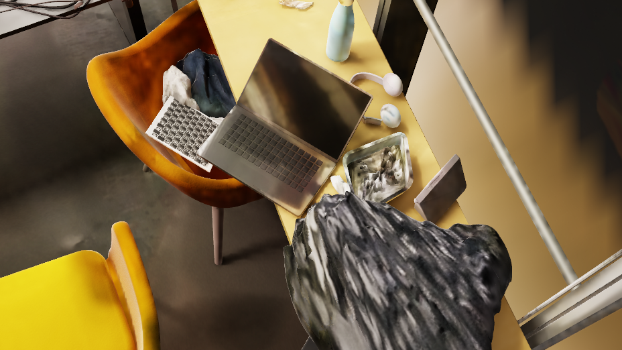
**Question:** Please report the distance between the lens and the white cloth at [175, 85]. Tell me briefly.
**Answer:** Somewhere near 2.1 metres.

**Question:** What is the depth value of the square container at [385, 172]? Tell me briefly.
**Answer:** Close to 1.8 metres.

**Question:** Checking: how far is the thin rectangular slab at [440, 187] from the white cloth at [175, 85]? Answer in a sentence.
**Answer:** That's roughly 0.9 metres.

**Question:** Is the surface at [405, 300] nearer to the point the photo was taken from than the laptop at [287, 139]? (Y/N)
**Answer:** Y

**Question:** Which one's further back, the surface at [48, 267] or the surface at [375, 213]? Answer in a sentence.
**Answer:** That would be the surface at [48, 267].

